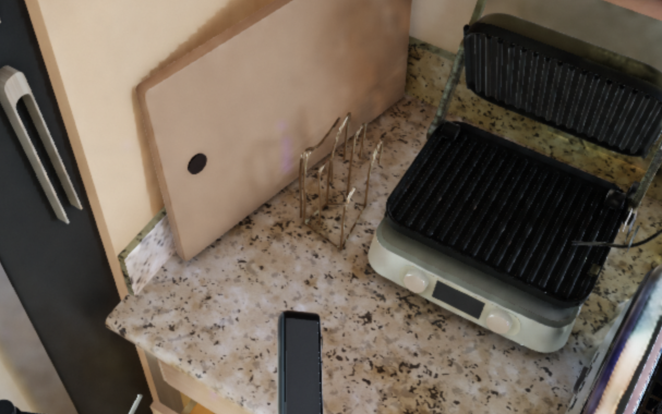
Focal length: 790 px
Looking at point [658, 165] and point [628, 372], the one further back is point [658, 165].
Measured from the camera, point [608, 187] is 1.12 m away.
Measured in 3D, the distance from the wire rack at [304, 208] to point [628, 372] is 0.50 m.
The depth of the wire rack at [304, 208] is 1.13 m.
